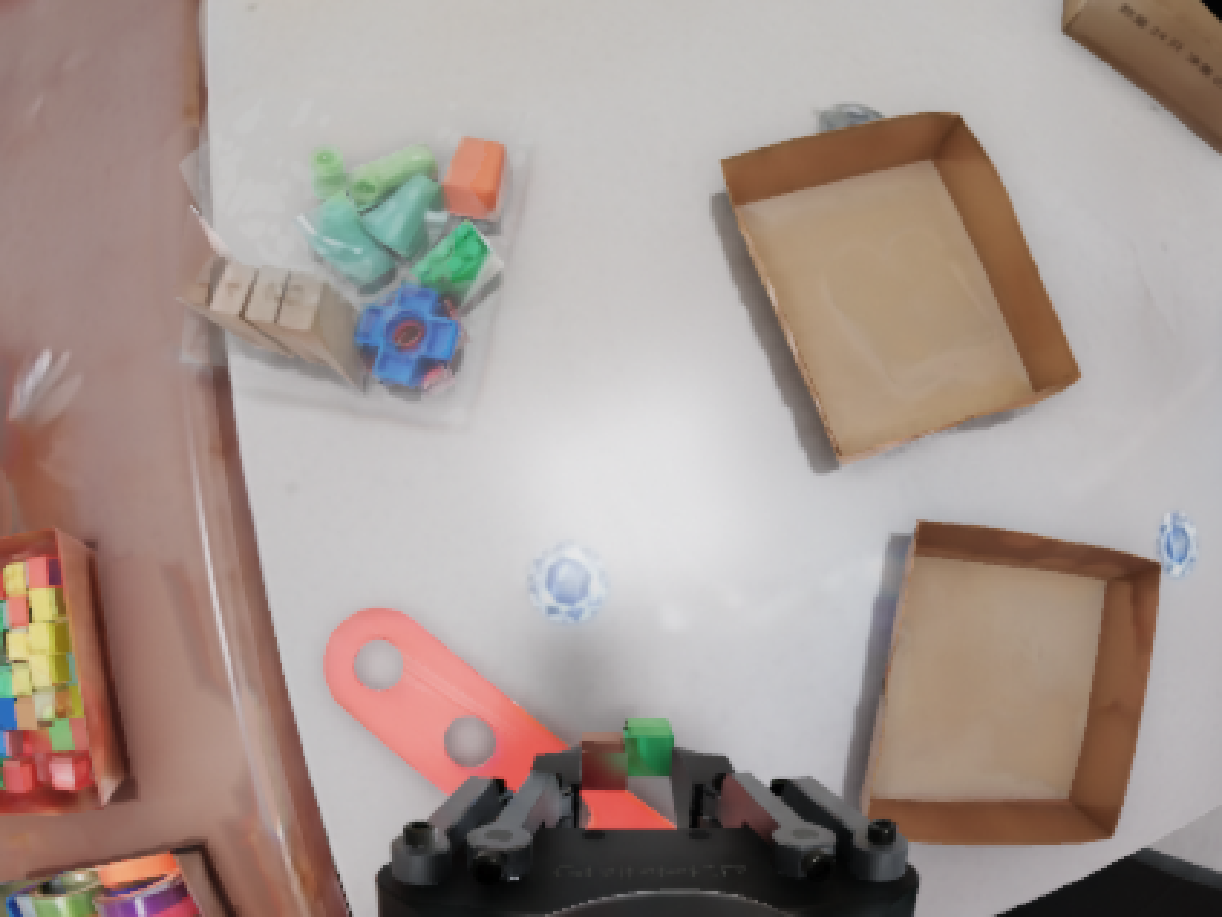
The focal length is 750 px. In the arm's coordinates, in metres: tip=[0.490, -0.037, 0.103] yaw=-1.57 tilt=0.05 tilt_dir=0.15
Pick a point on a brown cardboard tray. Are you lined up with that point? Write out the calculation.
Brown cardboard tray: pixel (874, 269)
Going straight down, the gripper lands at: (624, 745)
Error right in the picture ≈ 0.117 m
Error up in the picture ≈ 0.195 m
Picture right, in the arm's axes = (cos(yaw), sin(yaw)) = (cos(-1.57), sin(-1.57)) = (0.001, -1.000)
Picture up, in the arm's axes = (-sin(yaw), cos(yaw)) = (1.000, 0.001)
Move = error right * picture right + error up * picture up = 0.117 * (0.001, -1.000) + 0.195 * (1.000, 0.001) = (0.195, -0.117) m
Target = tip + move = (0.490, -0.037) + (0.195, -0.117) = (0.685, -0.154) m
Distance to move = sqrt(0.195^2 + (-0.117)^2) = 0.227 m
Lined up (within 0.02 m)? 0.227 >= 0.02, so no
